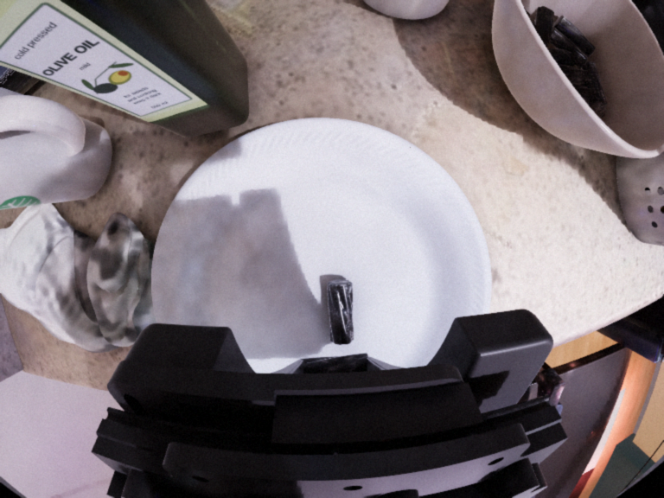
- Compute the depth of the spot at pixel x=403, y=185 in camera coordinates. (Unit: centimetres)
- 16.5 centimetres from the camera.
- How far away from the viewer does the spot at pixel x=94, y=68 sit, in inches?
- It's about 2.7 inches away.
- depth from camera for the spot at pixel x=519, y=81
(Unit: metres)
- 0.128 metres from the camera.
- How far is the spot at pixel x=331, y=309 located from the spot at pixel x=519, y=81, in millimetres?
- Roughly 179 millimetres in a straight line.
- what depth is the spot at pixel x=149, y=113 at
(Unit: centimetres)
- Depth: 12.2 centimetres.
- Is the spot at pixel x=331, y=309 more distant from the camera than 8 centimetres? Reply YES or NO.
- YES
